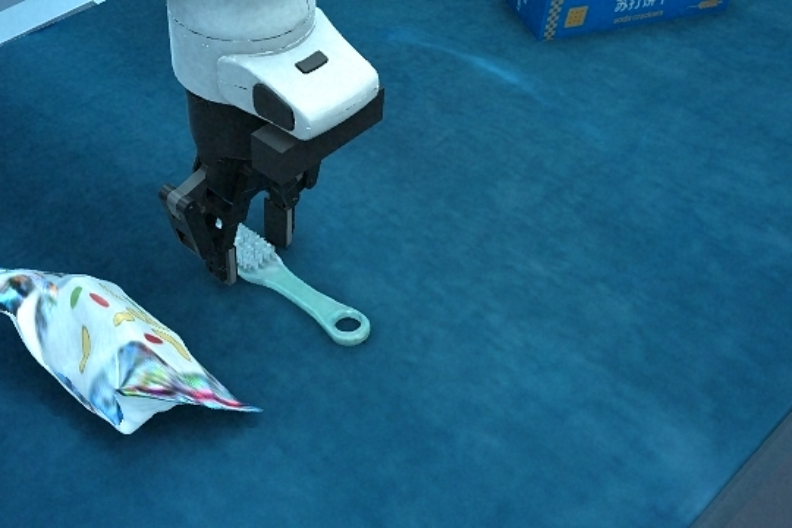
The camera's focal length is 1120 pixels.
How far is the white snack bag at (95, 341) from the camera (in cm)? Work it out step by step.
Physical size ≈ 6.7 cm
Opposite edges: (60, 382), (132, 300)
Apparent size = √((132 − 60)² + (382 − 300)²) = 109 px
Distance = focal length × physical size / apparent size = 1120 × 6.7 / 109 = 68.8 cm
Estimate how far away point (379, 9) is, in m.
1.071
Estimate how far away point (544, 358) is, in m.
0.777
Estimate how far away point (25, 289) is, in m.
0.696
